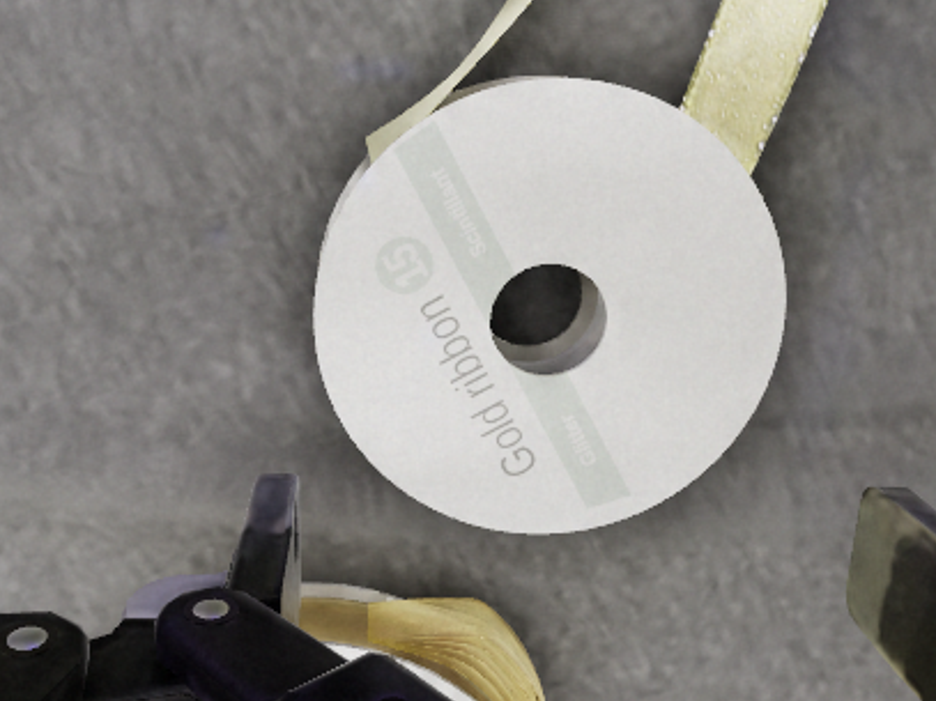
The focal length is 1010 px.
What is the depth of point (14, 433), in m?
0.204
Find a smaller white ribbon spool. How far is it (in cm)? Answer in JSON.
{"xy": [419, 380], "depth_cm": 18.1}
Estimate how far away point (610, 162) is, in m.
0.170
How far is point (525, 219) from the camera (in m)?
0.172
